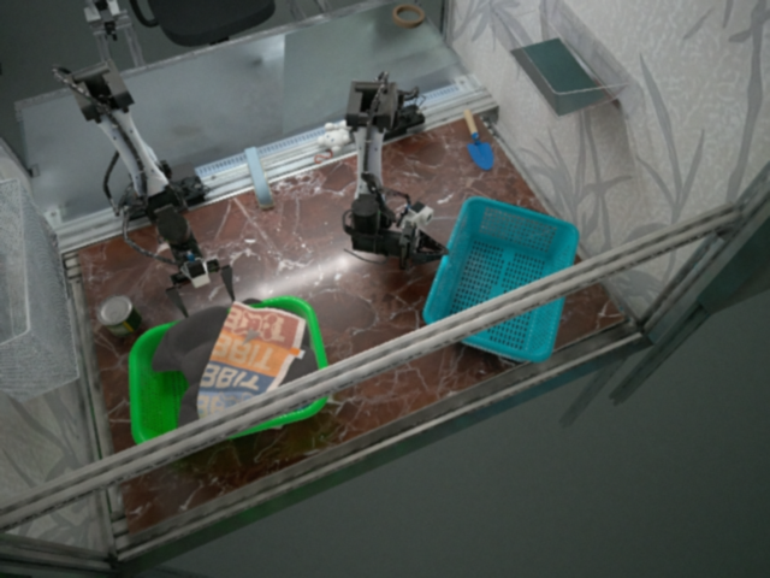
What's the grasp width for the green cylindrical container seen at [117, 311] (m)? approximately 0.10 metres
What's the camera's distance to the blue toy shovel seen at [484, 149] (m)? approximately 1.50 metres
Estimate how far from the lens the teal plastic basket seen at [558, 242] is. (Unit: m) approximately 1.29 metres
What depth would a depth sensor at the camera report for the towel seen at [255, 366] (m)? approximately 1.11 metres
